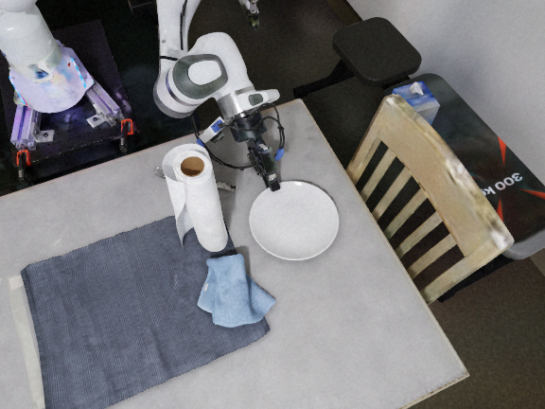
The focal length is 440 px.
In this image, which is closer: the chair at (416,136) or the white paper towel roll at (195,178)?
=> white paper towel roll
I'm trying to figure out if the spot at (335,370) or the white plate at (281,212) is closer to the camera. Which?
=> spot at (335,370)
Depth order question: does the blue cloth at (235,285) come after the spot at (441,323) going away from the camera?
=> no
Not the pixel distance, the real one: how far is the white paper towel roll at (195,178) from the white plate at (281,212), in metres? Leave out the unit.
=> 0.32
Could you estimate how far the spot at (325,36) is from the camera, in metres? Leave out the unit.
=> 2.39
